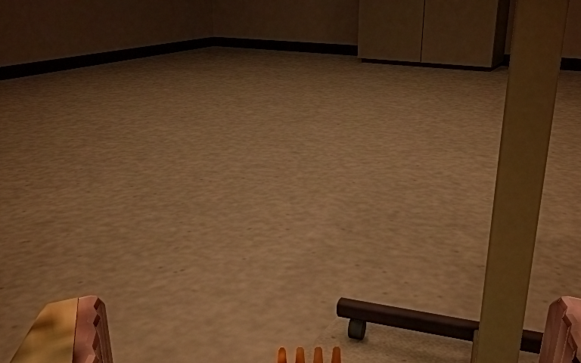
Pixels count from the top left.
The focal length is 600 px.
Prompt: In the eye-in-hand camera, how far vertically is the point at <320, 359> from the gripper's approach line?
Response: 6.7 cm down

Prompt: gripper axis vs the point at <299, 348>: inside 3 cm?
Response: no

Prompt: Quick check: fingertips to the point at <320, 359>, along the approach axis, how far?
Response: 7.4 cm

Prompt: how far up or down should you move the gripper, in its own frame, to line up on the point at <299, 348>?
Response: 6.2 cm down

